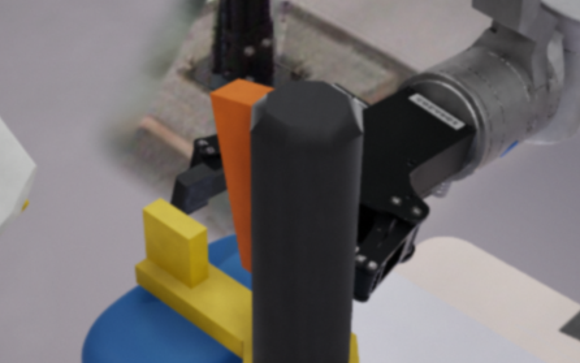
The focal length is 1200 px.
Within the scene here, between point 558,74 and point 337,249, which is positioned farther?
point 558,74

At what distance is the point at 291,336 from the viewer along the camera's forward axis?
1.107ft

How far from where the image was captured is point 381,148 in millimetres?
543

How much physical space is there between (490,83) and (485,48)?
1.35 inches

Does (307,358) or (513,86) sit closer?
(307,358)

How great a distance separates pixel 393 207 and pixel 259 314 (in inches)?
7.06

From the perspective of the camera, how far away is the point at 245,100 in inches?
12.53

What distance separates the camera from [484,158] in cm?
58.2

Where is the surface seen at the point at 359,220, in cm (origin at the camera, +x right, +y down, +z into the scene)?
(3.1, 1.7, 53.4)

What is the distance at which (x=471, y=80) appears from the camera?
58.0 centimetres

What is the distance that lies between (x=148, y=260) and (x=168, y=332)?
0.03 m

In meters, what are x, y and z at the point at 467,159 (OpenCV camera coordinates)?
(0.087, -0.011, 0.584)

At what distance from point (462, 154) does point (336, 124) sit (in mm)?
287

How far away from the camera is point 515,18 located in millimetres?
566

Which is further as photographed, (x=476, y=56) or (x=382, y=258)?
(x=476, y=56)

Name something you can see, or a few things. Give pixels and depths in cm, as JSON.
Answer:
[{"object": "handle", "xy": [298, 322], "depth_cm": 33.4}]

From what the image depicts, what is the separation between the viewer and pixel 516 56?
0.61m

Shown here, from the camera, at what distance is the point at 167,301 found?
387 millimetres
